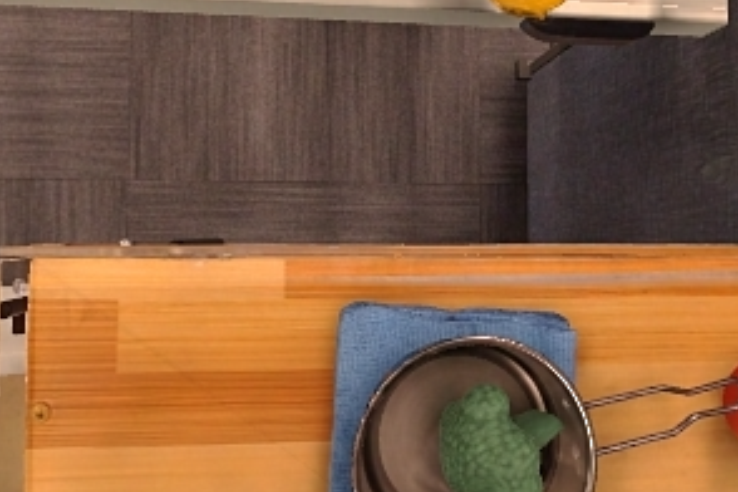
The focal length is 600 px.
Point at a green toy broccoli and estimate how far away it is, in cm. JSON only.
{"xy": [488, 448], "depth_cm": 21.7}
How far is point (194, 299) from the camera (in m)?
0.258
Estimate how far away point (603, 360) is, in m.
0.277
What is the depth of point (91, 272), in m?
0.254
